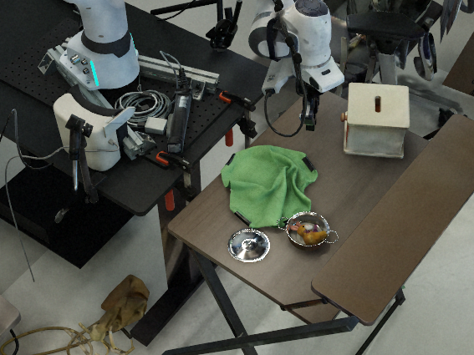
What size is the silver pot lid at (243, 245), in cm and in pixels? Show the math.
Real size ≈ 9.7 cm
Opposite edges: (227, 245), (269, 245)
Apparent size = 269 - 227 = 42 px
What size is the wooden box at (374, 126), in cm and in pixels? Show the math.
Real size ≈ 18.3 cm
Opposite edges: (372, 156), (377, 84)
Apparent size = sqrt((377 - 372)^2 + (156 - 84)^2) = 72 px
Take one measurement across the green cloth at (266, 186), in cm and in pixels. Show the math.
Real size ≈ 19.0 cm
Opposite edges: (230, 188), (308, 185)
Apparent size = sqrt((308 - 230)^2 + (188 - 185)^2) = 78 px
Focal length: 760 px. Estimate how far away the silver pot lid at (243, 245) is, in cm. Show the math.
Distance = focal length * real size / apparent size = 760 * 9.7 / 42 = 175.5 cm
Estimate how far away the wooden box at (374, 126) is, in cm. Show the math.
Distance = focal length * real size / apparent size = 760 * 18.3 / 72 = 193.2 cm
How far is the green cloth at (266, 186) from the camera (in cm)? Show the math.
Distance = focal length * real size / apparent size = 760 * 19.0 / 78 = 185.1 cm
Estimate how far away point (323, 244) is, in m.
1.743
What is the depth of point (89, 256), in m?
2.483
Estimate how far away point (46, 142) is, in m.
1.941
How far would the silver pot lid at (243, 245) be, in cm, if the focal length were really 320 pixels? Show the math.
Distance = focal length * real size / apparent size = 320 * 9.7 / 42 = 73.9 cm
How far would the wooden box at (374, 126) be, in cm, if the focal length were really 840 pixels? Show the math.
Distance = focal length * real size / apparent size = 840 * 18.3 / 72 = 213.5 cm
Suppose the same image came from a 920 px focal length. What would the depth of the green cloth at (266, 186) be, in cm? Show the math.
Distance = focal length * real size / apparent size = 920 * 19.0 / 78 = 224.1 cm
